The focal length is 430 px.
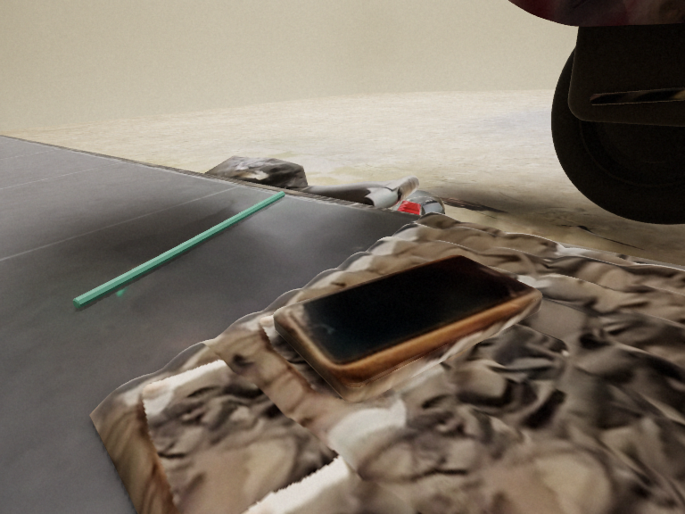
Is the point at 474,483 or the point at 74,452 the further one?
the point at 74,452

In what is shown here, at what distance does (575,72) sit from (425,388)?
2.294 ft

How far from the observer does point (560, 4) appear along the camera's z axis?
2.110 feet

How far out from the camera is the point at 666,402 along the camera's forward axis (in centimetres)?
18.8

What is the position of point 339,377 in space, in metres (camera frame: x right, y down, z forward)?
(-0.001, 0.056, 0.197)

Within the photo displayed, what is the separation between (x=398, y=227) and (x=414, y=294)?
19.1cm

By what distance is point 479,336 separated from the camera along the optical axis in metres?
0.226

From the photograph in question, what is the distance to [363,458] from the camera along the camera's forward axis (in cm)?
17.4

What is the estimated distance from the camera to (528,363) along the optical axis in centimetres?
21.6

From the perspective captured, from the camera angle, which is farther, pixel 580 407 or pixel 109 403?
pixel 109 403

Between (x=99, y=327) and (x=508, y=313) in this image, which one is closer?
(x=508, y=313)

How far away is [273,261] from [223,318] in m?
0.094

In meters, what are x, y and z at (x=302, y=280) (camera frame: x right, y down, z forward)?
(-0.033, 0.020, 0.353)

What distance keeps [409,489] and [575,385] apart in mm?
99

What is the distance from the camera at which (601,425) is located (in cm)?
17.8

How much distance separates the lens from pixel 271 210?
1.743 feet

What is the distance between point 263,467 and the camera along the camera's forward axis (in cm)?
17.2

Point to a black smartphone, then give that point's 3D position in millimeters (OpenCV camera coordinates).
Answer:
(439,306), at (56, 29, 245)
